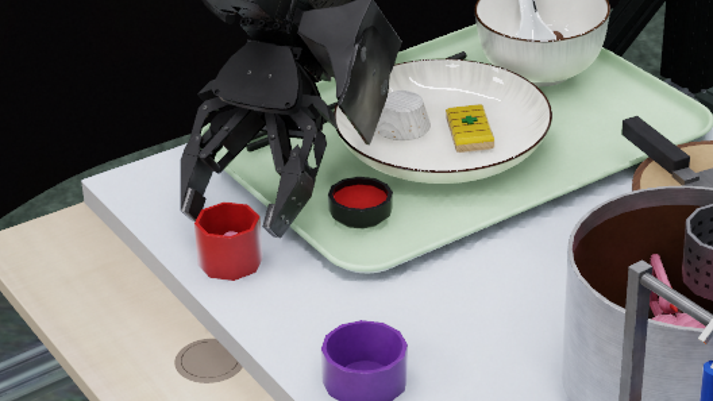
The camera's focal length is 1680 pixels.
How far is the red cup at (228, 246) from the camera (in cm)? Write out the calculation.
True size: about 6.3 cm
Edge pixels: (226, 202), (231, 280)
Size in the image = sqrt((231 - 226)^2 + (280 - 202)^2) = 78 px
Distance from the camera = focal length * true size / size in the image = 1680 * 6.3 / 78 = 135.7 cm
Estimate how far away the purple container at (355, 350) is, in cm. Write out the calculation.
True size: about 5.9 cm
Edge pixels: (321, 363), (407, 363)
Size in the image = 407 - 321 = 86 px
Distance from the camera = focal length * true size / size in the image = 1680 * 5.9 / 86 = 115.3 cm
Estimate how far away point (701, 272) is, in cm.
111.3
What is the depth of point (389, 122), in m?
1.412
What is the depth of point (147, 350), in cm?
125.6
